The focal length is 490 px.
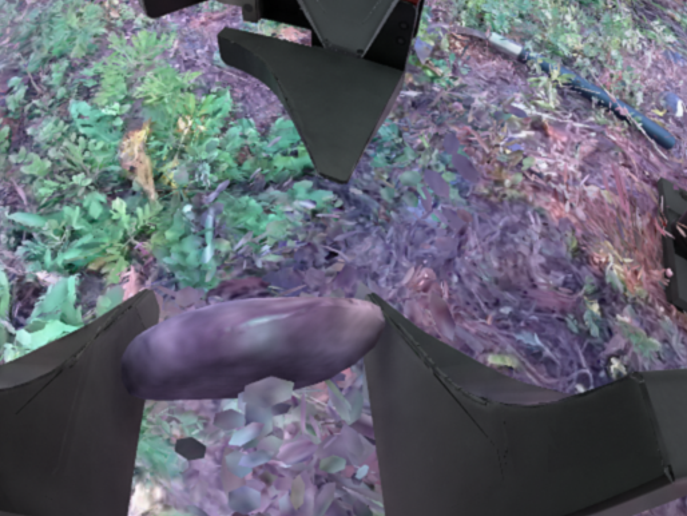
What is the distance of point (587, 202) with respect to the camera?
0.50 meters

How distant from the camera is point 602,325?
37.5cm

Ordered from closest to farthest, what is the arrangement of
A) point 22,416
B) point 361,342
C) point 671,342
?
point 22,416 < point 361,342 < point 671,342

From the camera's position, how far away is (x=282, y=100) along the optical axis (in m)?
0.23

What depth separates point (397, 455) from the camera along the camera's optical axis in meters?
0.11

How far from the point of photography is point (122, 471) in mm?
107

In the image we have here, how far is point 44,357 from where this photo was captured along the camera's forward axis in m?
0.08

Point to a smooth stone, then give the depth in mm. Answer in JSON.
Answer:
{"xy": [249, 336], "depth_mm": 94}

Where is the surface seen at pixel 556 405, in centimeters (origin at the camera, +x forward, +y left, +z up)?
(4.9, -2.4, -1.6)

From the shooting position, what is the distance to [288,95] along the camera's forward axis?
0.22 m

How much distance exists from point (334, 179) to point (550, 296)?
0.28 m

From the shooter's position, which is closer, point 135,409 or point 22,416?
point 22,416

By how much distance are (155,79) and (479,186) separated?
0.34 m

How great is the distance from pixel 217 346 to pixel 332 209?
32.3 cm

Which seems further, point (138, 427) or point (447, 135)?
point (447, 135)

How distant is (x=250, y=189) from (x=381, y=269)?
14.2 cm

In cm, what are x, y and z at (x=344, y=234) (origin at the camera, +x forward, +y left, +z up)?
(40.3, -0.1, 1.9)

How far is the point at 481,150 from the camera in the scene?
20.45 inches
